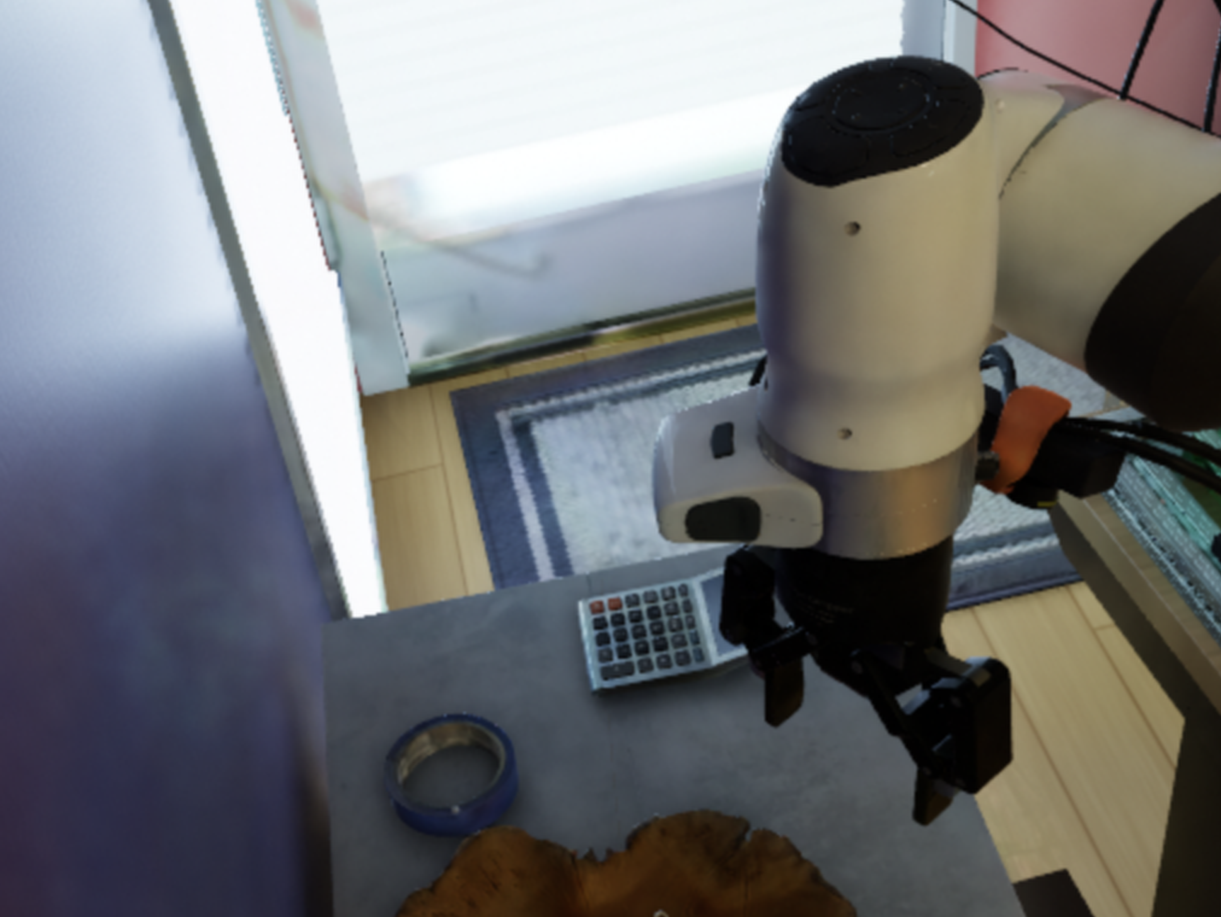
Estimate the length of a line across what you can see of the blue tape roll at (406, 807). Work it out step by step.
Actual span ≈ 9.2 cm
Edge pixels: (390, 798), (513, 753)
Apparent span = √((513 − 390)² + (798 − 753)²) = 131 px
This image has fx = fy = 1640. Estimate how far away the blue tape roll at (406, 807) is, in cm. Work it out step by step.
Depth = focal length × actual span ÷ apparent span = 1640 × 9.2 ÷ 131 = 115.2 cm
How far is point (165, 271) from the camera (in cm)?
111.4
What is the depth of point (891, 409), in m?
0.606
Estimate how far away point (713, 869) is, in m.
1.058
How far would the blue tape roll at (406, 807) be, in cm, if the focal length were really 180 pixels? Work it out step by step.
Depth = focal length × actual span ÷ apparent span = 180 × 9.2 ÷ 131 = 12.6 cm
